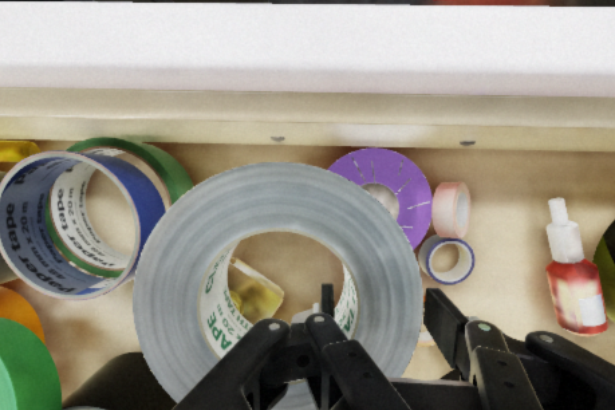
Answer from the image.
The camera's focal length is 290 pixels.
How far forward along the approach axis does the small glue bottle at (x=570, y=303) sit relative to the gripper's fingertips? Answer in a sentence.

The fingertips would come level with the small glue bottle at (x=570, y=303) after a forward move of 0.030m.

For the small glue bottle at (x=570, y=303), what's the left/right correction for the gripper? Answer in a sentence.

Relative to the jaws, the side-to-side position of the small glue bottle at (x=570, y=303) is 0.129m right.

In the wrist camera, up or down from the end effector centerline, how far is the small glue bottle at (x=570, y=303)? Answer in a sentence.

According to the wrist camera, the small glue bottle at (x=570, y=303) sits relative to the claw's center line at 0.013m down.

